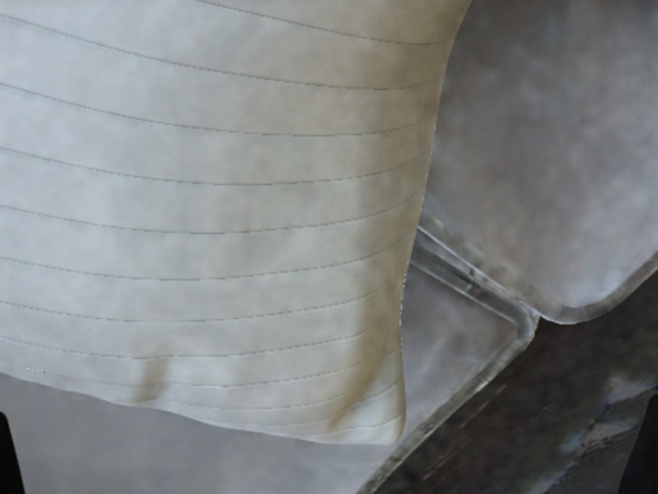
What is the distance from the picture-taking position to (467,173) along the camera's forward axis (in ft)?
1.071

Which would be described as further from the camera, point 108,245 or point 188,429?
point 188,429

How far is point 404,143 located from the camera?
212 millimetres

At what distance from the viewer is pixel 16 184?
164mm

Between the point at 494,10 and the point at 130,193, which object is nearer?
the point at 130,193

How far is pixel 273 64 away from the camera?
0.167 metres

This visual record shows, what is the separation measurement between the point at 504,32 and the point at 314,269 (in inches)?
5.50

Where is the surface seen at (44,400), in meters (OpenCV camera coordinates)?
(-0.130, 0.070, 0.349)

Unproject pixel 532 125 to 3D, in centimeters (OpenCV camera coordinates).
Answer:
(8.3, -5.0, 31.2)

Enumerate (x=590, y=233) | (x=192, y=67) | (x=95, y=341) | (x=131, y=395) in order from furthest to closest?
1. (x=590, y=233)
2. (x=131, y=395)
3. (x=95, y=341)
4. (x=192, y=67)

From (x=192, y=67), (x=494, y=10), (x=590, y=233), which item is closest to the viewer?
(x=192, y=67)

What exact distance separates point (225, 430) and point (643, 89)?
238 millimetres

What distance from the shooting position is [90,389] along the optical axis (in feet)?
0.686

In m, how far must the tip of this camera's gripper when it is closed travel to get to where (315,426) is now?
0.136

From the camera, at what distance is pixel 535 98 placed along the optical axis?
305 mm

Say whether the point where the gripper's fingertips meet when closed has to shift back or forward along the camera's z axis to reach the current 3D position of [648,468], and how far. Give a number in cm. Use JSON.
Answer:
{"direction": "back", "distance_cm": 1.7}

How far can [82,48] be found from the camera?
0.500 feet

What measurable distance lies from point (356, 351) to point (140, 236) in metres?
0.083

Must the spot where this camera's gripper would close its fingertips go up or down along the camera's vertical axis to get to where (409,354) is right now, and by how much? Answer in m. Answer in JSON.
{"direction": "down", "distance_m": 0.027}

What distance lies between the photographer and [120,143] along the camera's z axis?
16.4 centimetres

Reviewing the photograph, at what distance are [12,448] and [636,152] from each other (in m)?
0.288

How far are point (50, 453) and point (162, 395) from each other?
17.6 cm

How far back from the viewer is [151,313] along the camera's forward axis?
0.188 m

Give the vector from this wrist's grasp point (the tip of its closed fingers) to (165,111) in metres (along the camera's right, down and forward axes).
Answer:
(-0.034, -0.053, 0.045)

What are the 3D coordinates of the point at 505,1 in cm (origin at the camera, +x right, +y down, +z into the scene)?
(6.5, -9.1, 28.2)
